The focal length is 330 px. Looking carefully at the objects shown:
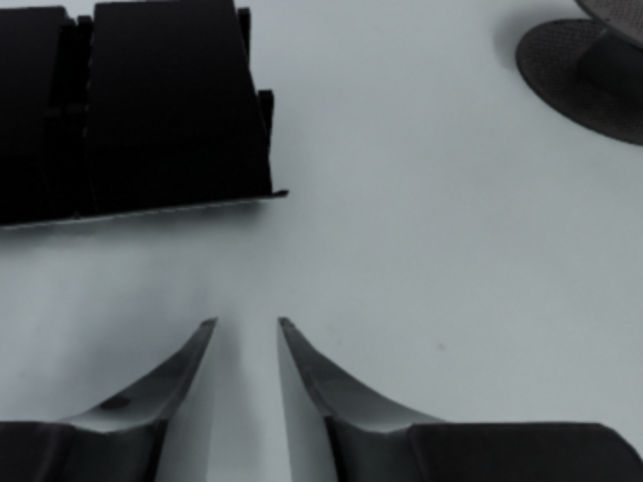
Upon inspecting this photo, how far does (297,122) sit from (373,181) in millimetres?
90

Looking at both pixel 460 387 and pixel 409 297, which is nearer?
pixel 460 387

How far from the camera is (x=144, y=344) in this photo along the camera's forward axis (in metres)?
0.186

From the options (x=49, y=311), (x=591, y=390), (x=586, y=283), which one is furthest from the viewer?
(x=586, y=283)

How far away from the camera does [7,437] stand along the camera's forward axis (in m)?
0.024

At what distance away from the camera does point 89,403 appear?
16.2 centimetres

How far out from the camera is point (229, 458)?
168mm

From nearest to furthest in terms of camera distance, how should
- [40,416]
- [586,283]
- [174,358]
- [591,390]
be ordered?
[174,358], [40,416], [591,390], [586,283]

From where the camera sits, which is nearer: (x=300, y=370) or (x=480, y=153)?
(x=300, y=370)

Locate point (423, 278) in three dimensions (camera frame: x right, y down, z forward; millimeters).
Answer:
(66, 28, 255)

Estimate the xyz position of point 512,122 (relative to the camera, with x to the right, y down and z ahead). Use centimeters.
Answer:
(16.5, -10.6, 36.4)

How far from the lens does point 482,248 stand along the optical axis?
27.9cm

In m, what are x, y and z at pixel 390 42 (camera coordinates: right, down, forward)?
(0.064, -0.211, 0.403)

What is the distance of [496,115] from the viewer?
0.366m

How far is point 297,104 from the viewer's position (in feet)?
1.070

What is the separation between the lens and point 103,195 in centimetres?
16.4

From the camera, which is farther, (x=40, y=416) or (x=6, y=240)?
(x=6, y=240)

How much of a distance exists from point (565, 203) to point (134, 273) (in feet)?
1.115

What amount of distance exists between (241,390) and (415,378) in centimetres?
10.6

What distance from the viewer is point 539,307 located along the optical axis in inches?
10.31

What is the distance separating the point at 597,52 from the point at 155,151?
43.6cm

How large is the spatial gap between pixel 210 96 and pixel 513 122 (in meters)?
0.290

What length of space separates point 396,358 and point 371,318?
28 mm
